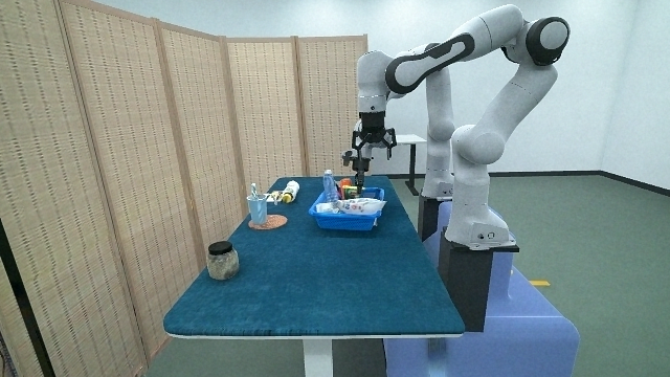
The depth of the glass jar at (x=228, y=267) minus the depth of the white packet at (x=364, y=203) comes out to -24 cm.
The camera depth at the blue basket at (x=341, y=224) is 119 cm.
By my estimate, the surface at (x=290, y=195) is 151 cm from the camera.
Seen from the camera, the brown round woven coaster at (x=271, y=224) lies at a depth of 127 cm.
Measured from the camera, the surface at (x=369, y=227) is 118 cm away.
